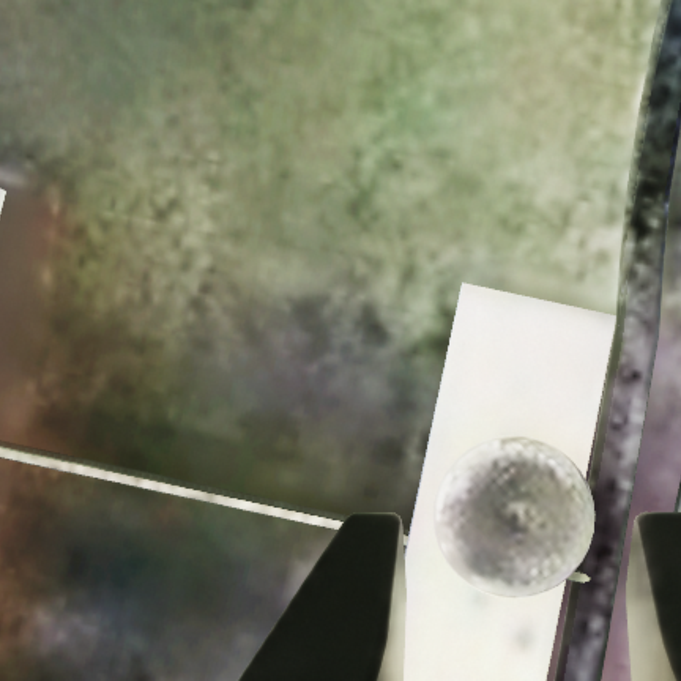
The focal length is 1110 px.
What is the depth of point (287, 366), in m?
0.12
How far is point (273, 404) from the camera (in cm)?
12.4
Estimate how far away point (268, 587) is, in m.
0.12
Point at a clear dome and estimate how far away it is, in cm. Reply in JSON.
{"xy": [538, 519], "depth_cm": 10.5}
